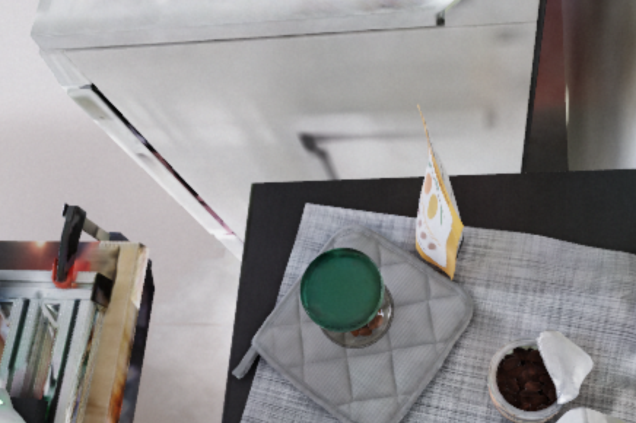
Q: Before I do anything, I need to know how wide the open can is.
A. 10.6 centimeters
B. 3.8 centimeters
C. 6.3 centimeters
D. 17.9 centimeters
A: A
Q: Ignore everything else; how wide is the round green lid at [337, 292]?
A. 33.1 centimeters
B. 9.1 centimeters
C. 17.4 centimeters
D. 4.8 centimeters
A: B
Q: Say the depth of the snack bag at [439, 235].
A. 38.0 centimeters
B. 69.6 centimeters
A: B
